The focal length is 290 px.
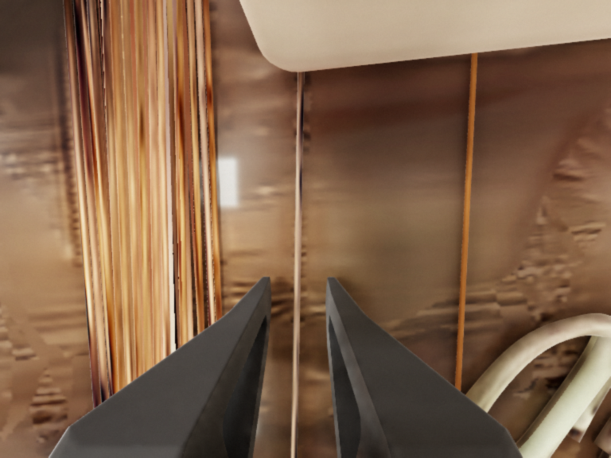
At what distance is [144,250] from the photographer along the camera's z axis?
0.114m

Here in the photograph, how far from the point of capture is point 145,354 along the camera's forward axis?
114 mm

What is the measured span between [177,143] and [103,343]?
0.089 meters

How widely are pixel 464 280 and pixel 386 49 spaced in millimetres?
93

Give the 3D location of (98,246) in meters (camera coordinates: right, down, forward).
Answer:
(-0.088, 0.008, 0.124)

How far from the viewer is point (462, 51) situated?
0.101 metres

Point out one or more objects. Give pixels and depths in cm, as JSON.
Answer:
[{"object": "single skewer", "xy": [295, 336], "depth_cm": 12.2}, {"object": "bamboo skewer", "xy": [115, 85], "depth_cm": 11.3}, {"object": "scissors", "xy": [585, 381], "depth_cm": 11.7}]

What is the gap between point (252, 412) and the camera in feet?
0.290

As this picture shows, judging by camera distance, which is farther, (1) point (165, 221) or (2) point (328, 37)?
(1) point (165, 221)

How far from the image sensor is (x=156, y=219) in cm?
11.4

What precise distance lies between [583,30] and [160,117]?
0.492ft

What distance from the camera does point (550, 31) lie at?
9.5 centimetres

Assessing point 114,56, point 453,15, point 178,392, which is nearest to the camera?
point 178,392

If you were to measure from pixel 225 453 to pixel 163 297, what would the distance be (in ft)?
0.225

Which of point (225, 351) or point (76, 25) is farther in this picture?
point (76, 25)

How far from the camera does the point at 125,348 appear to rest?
114mm

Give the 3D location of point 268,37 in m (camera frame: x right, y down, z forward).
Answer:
(-0.011, -0.056, 0.086)

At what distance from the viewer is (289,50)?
90mm
